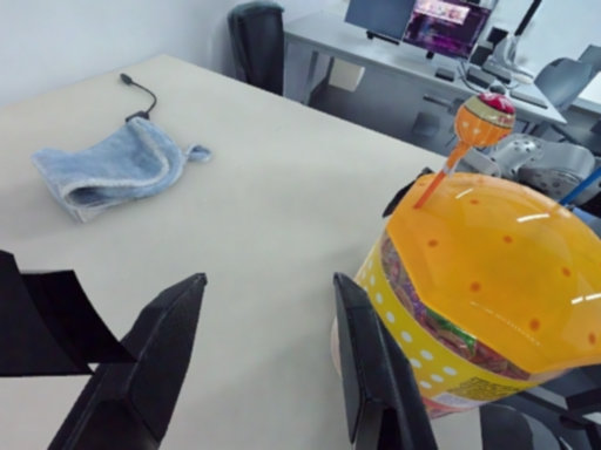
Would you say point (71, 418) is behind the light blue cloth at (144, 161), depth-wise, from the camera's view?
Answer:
No.
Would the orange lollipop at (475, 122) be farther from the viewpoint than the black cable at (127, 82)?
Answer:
No.
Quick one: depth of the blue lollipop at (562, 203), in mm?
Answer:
Approximately 188mm.
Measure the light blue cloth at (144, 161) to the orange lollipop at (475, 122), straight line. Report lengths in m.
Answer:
Approximately 0.444m.
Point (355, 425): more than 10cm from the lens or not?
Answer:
No.
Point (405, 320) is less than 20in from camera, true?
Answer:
Yes.
